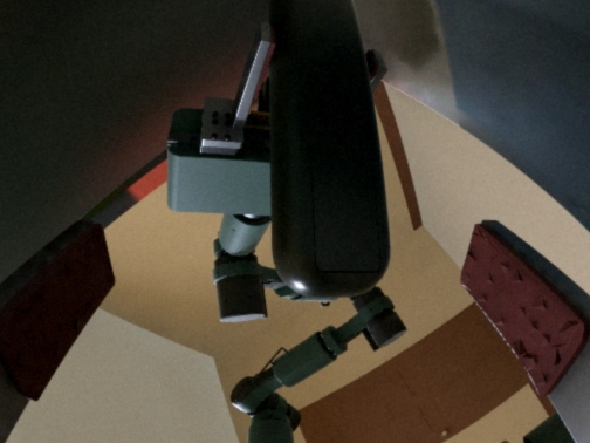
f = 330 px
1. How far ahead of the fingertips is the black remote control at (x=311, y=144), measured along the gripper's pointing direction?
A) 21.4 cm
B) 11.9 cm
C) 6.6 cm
C
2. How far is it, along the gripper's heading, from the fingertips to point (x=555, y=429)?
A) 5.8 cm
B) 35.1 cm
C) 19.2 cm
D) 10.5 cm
A
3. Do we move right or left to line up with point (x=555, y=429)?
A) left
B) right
B
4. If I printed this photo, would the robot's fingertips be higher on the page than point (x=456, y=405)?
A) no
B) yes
B
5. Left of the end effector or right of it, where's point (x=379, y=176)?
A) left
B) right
B
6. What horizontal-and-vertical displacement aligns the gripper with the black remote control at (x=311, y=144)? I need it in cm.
right 1.0 cm, then up 1.3 cm
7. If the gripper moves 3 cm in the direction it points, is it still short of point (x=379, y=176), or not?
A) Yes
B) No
A
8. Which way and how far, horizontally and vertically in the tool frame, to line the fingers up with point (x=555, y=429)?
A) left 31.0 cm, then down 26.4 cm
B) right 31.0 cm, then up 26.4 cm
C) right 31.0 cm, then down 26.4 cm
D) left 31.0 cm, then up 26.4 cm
C
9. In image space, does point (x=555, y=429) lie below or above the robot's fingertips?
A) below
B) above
A
